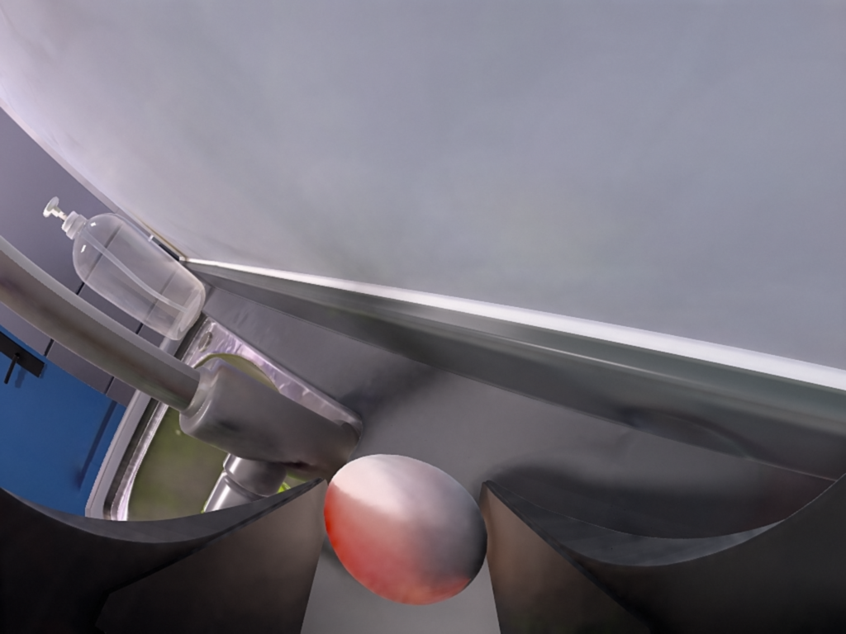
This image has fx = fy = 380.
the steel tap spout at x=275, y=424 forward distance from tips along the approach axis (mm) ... 63
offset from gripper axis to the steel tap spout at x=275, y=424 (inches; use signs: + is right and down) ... -2.7, 1.4
